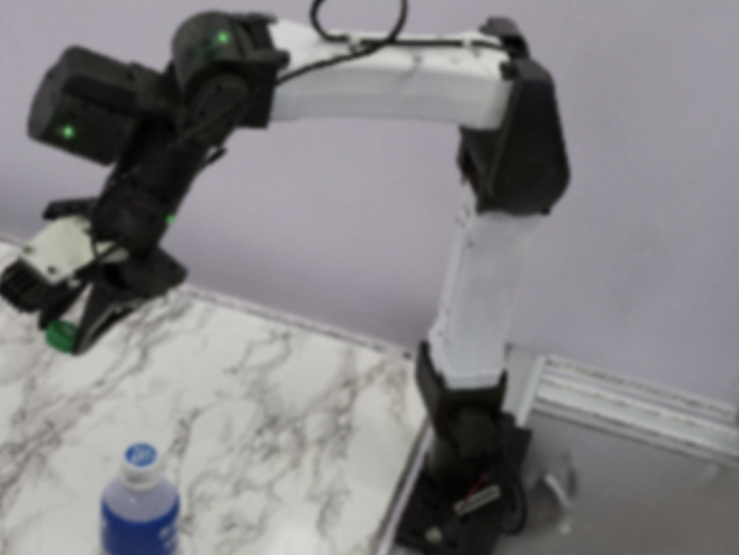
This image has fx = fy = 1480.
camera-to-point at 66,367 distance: 1.5 m.
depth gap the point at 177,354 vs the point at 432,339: 0.2 m.
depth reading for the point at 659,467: 1.5 m.
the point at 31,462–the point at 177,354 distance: 0.2 m.
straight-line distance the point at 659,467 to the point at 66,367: 0.6 m.
